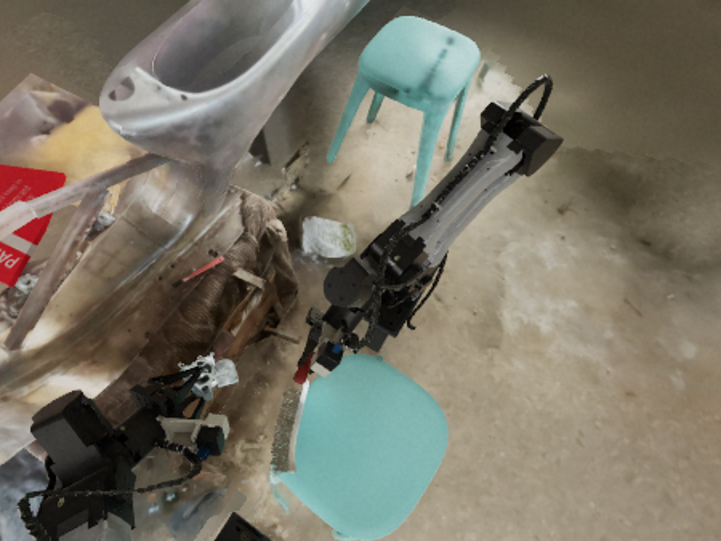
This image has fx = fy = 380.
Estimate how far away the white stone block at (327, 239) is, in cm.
129.0
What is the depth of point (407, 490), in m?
0.687
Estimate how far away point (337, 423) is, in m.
0.734
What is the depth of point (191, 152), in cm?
58.6
